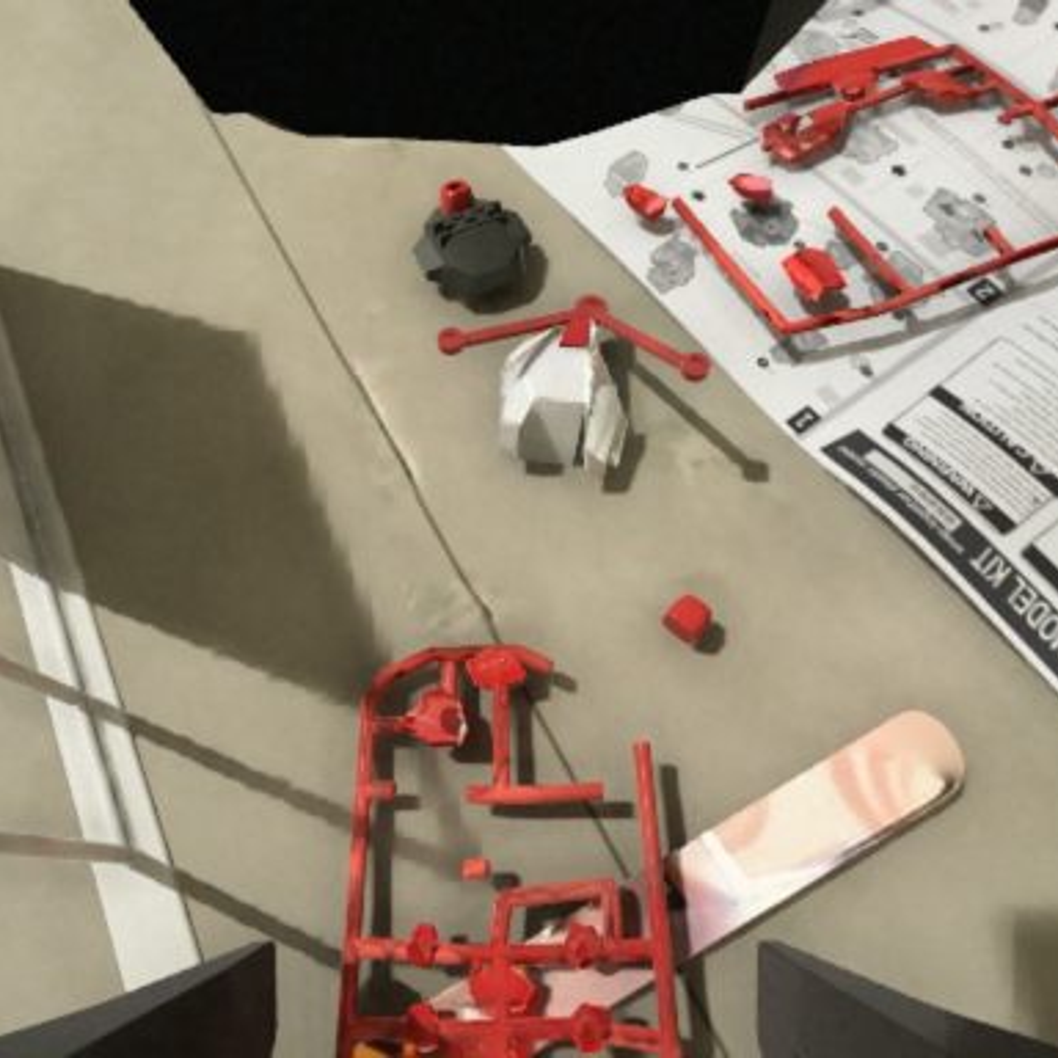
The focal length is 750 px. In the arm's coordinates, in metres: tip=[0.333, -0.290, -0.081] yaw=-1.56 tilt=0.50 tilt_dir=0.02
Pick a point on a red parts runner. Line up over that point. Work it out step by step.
Red parts runner: pixel (508, 987)
Where the gripper would land: (517, 981)
Offset right in the picture ≈ -0.002 m
Offset up in the picture ≈ -0.001 m
Picture right, in the arm's axes = (cos(yaw), sin(yaw)) = (cos(-1.56), sin(-1.56)) = (0.011, -1.000)
Picture up, in the arm's axes = (-sin(yaw), cos(yaw)) = (1.000, 0.011)
Move = offset right × picture right + offset up × picture up = -0.002 × (0.011, -1.000) + (-0.001) × (1.000, 0.011) = (-0.001, 0.002) m
New position = tip + move = (0.333, -0.290) + (-0.001, 0.002) = (0.332, -0.288) m
Length of the move = √((-0.001)² + 0.002²) = 0.002 m
Lined up to begin with (within 0.02 m)? 0.002 < 0.02, so yes
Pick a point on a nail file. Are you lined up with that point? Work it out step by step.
Nail file: pixel (907, 745)
Where the gripper would land: (517, 981)
Offset right in the picture ≈ 0.067 m
Offset up in the picture ≈ 0.034 m
Picture right, in the arm's axes = (cos(yaw), sin(yaw)) = (cos(-1.56), sin(-1.56)) = (0.011, -1.000)
Picture up, in the arm's axes = (-sin(yaw), cos(yaw)) = (1.000, 0.011)
Move = offset right × picture right + offset up × picture up = 0.067 × (0.011, -1.000) + 0.034 × (1.000, 0.011) = (0.035, -0.067) m
New position = tip + move = (0.333, -0.290) + (0.035, -0.067) = (0.368, -0.357) m
Length of the move = √(0.035² + (-0.067)²) = 0.076 m
Lined up (within 0.02 m)? 0.076 ≥ 0.02, so no
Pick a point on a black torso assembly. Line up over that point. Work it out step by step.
Black torso assembly: pixel (489, 238)
Where the gripper would land: (517, 981)
Offset right in the picture ≈ -0.007 m
Offset up in the picture ≈ 0.145 m
Picture right, in the arm's axes = (cos(yaw), sin(yaw)) = (cos(-1.56), sin(-1.56)) = (0.011, -1.000)
Picture up, in the arm's axes = (-sin(yaw), cos(yaw)) = (1.000, 0.011)
Move = offset right × picture right + offset up × picture up = -0.007 × (0.011, -1.000) + 0.145 × (1.000, 0.011) = (0.145, 0.009) m
New position = tip + move = (0.333, -0.290) + (0.145, 0.009) = (0.478, -0.281) m
Length of the move = √(0.145² + 0.009²) = 0.145 m
Lined up to begin with (within 0.02 m)? 0.145 ≥ 0.02, so no
